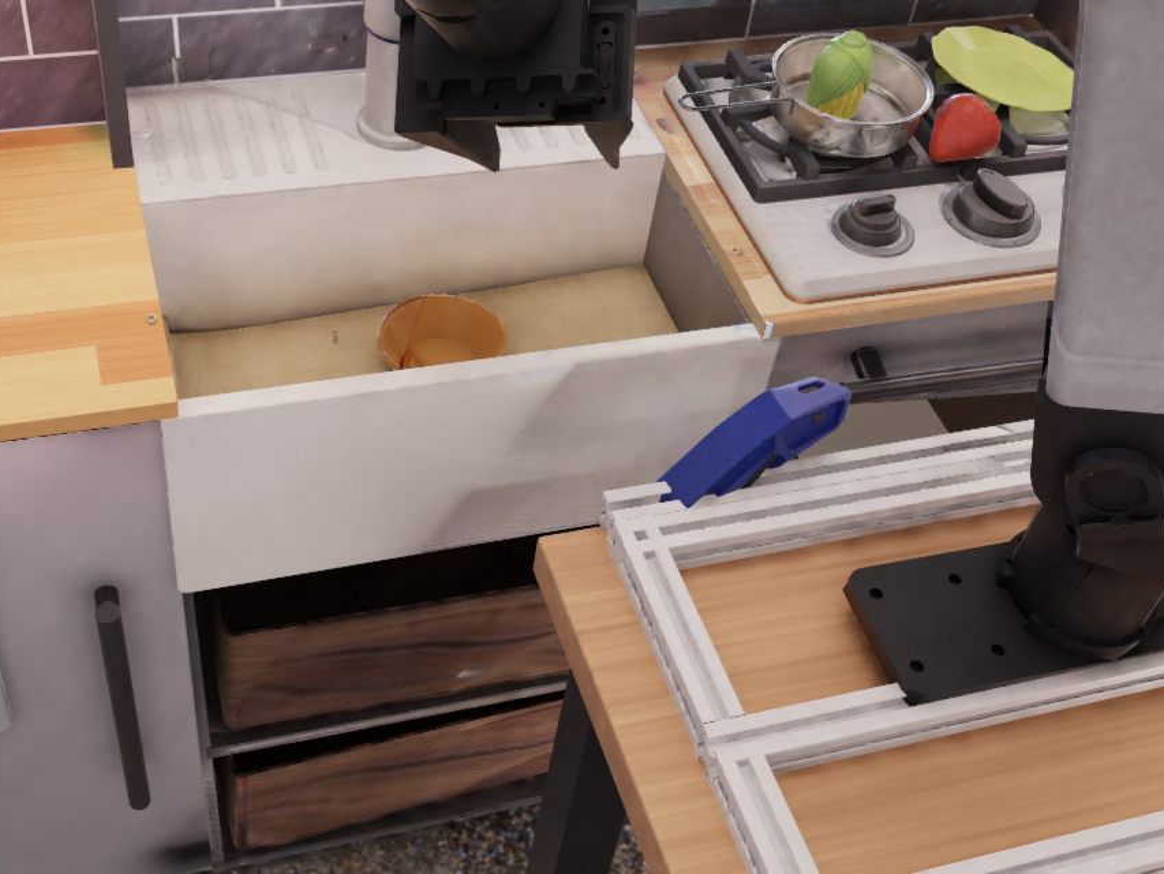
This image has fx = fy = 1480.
The physical width of the red strawberry comes out to 3.9 cm.
